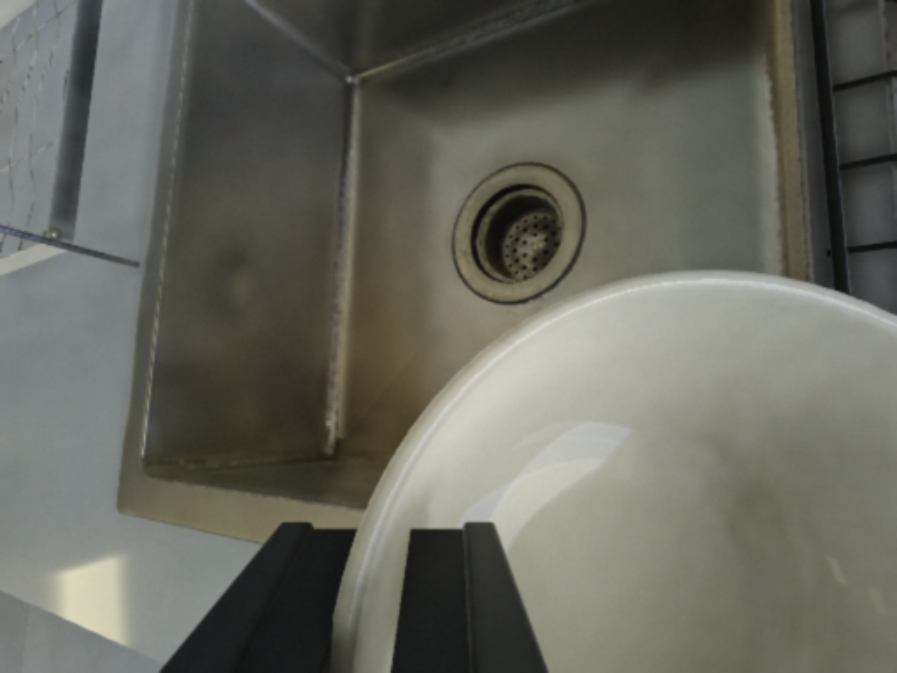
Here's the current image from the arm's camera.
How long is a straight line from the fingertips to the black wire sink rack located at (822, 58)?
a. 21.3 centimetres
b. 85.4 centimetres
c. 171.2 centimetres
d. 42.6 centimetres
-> a
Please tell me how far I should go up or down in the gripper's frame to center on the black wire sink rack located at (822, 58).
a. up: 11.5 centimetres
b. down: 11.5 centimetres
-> a
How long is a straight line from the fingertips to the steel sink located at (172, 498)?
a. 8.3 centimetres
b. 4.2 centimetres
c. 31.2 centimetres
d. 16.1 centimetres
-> c
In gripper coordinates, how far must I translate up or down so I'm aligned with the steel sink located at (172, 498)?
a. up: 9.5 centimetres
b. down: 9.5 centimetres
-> b
